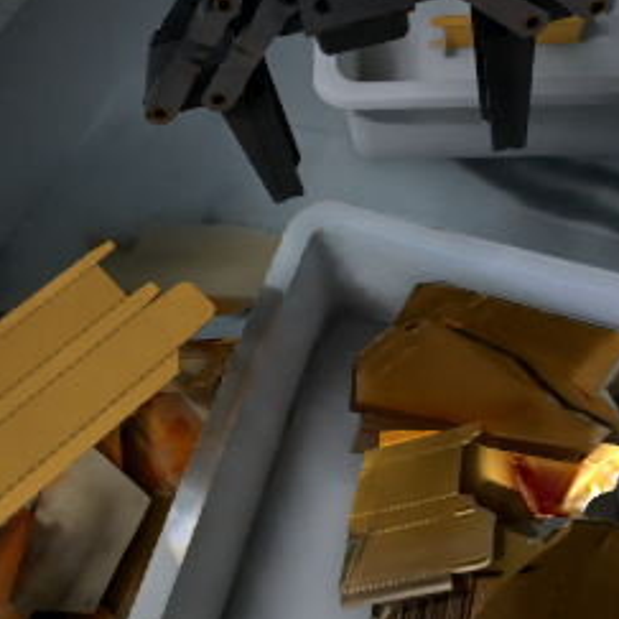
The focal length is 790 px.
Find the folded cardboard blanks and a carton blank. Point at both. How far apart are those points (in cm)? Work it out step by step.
Folded cardboard blanks: pixel (441, 398), depth ≈ 41.0 cm
Carton blank: pixel (80, 551), depth ≈ 41.6 cm
Difference in the image plane ≈ 20.7 cm
Depth difference = 41.6 − 41.0 = 0.6 cm
Distance = √(difference in the image plane² + depth difference²) = √(20.7² + 0.6²) = 20.7 cm
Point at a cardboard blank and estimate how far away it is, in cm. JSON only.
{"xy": [1, 459], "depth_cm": 27.0}
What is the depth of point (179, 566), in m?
0.36
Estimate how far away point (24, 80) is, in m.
0.64
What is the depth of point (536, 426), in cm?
39.6
